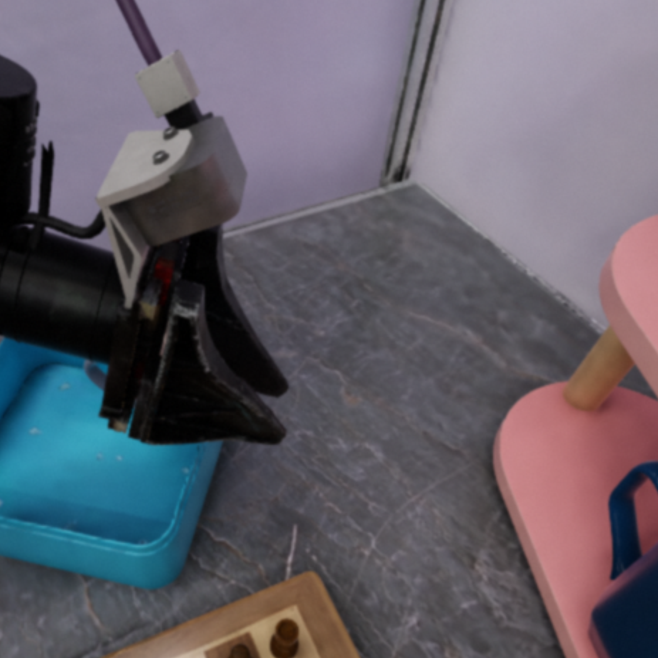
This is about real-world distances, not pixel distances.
The Euclidean distance from point (246,542) to point (179,628) measures 3 in.
Checking point (246,542) against point (179,628), the one with less depth is point (179,628).
The estimated depth of point (166,301) from the camera is 10 in.
The actual distance between point (478,263) and point (634,242) is close to 12 in.
The depth gap between point (634,242) and the farther point (73,441) is 3 in.
Point (478,263) lies at roughly 26 in from the camera.
The estimated depth of point (323,564) from the camera is 15 in.
Straight-line distance, point (73,441) to point (323,564): 9 in.
